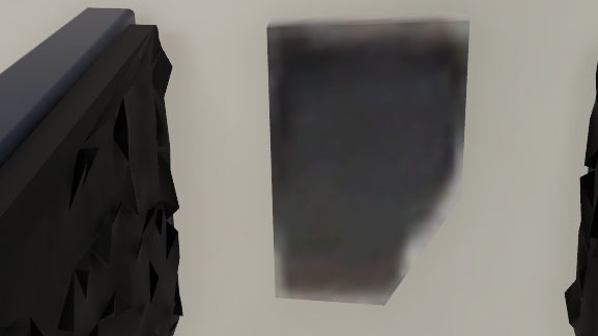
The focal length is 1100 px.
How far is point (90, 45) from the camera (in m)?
0.074
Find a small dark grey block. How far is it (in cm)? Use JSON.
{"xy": [368, 85], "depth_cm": 8.9}
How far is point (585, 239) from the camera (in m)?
0.088
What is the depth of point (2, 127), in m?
0.059
